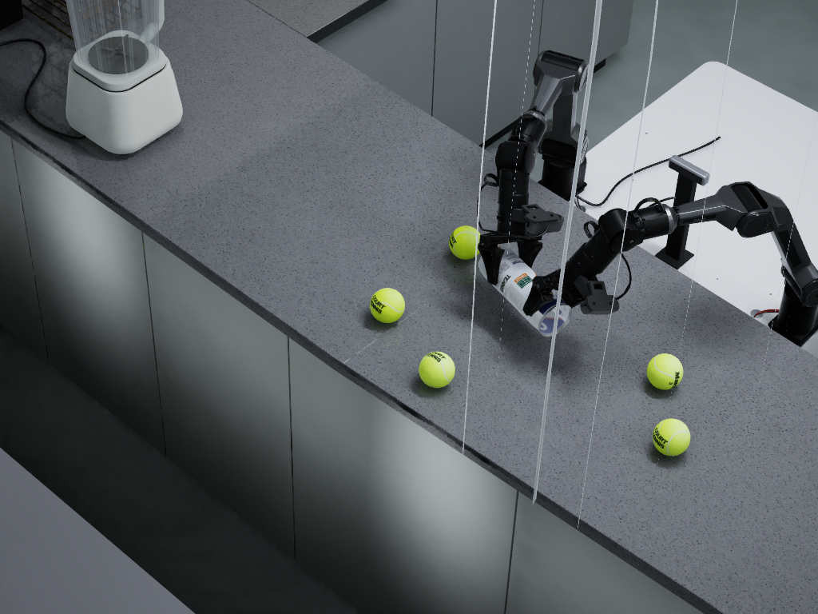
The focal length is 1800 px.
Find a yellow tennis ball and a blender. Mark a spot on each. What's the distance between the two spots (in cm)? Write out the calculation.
Yellow tennis ball: pixel (431, 365), depth ≈ 331.5 cm
Blender: pixel (144, 121), depth ≈ 376.6 cm
Gap in the image plane ≈ 77.3 cm
Depth gap = 376.6 - 331.5 = 45.1 cm
Distance = √(gap in the image plane² + depth gap²) = √(77.3² + 45.1²) = 89.5 cm
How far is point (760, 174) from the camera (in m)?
3.966
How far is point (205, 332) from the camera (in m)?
3.829
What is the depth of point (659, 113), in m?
4.111
